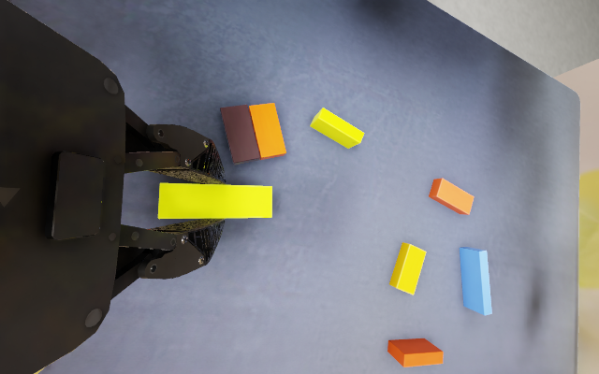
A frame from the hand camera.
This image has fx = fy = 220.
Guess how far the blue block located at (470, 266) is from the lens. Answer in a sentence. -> I'd estimate 0.306 metres.
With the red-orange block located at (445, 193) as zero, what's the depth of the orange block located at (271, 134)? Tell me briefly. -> Roughly -0.064 metres.
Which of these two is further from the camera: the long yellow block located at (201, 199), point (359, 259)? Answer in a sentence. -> Point (359, 259), it's more distant.
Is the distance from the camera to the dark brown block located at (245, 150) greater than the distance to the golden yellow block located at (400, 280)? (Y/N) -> N
